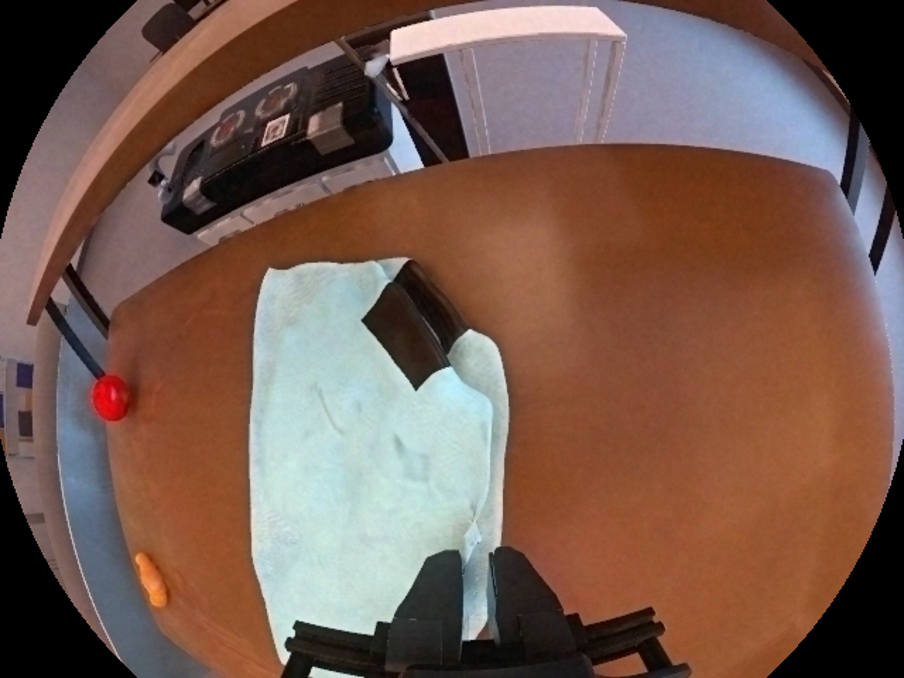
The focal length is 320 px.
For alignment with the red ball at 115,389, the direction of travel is left.
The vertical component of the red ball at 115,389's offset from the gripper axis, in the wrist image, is 2.6 cm up.
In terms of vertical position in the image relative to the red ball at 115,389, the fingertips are further down.
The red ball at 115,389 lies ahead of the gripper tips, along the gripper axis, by 8.2 cm.
